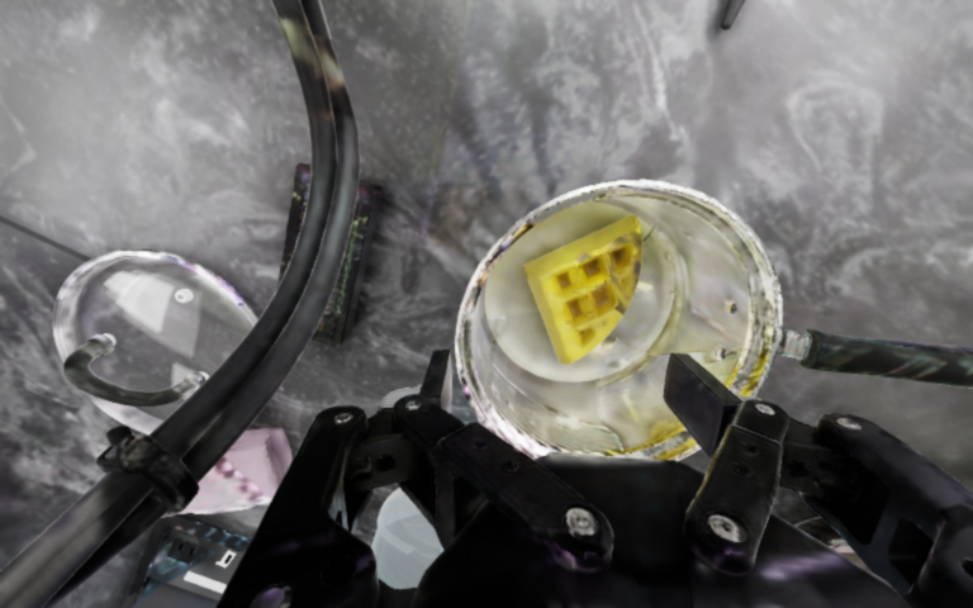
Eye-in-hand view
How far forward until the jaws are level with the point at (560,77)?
13.9 cm.
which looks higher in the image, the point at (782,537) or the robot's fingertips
The robot's fingertips.
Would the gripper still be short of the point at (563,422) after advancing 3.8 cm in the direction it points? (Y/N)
Y.
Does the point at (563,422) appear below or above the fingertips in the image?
Below.
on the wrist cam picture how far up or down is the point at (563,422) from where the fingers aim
Down 9.0 cm.
